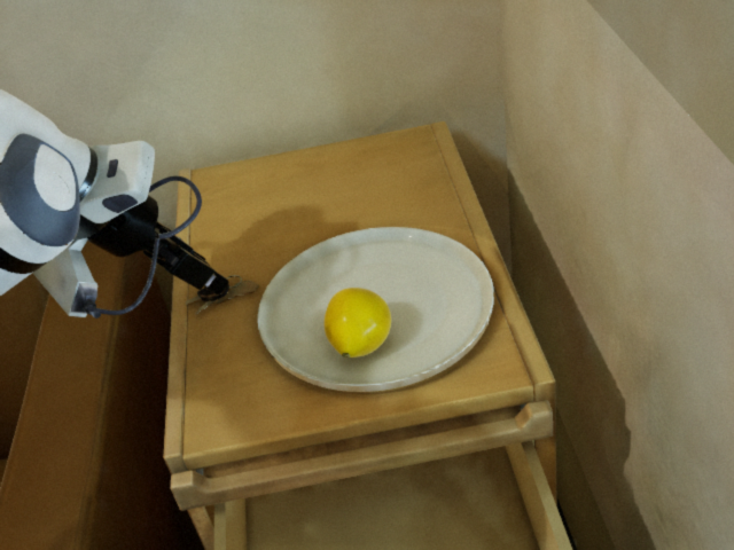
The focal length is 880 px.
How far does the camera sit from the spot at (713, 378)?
72.1 centimetres.

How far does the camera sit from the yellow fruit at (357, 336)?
89.8 centimetres.

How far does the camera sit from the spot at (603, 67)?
84.7 centimetres.

